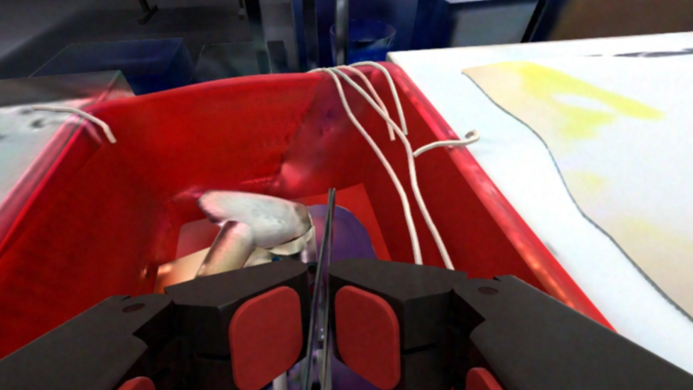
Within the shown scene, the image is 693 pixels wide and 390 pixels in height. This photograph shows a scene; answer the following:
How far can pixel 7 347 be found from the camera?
0.457 feet

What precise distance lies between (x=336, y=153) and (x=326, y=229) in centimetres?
19.9

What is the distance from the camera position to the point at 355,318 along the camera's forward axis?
10.4 cm

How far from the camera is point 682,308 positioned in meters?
0.13

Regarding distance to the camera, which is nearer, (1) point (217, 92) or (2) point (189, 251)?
(1) point (217, 92)

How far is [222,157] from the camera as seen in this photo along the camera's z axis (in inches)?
12.01

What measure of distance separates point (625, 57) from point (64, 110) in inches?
22.79

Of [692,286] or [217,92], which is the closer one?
[692,286]

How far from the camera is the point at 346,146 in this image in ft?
1.13

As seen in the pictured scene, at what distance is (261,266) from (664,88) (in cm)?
37.1

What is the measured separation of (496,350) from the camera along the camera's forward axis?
6.2cm

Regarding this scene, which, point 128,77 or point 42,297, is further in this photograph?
point 128,77

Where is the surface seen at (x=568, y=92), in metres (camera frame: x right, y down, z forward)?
(0.197, -0.091, 0.255)

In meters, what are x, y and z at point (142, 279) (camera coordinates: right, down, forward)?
(-0.182, 0.075, 0.244)

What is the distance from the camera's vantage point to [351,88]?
309 mm

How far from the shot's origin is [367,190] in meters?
0.36

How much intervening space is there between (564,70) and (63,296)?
1.499 ft
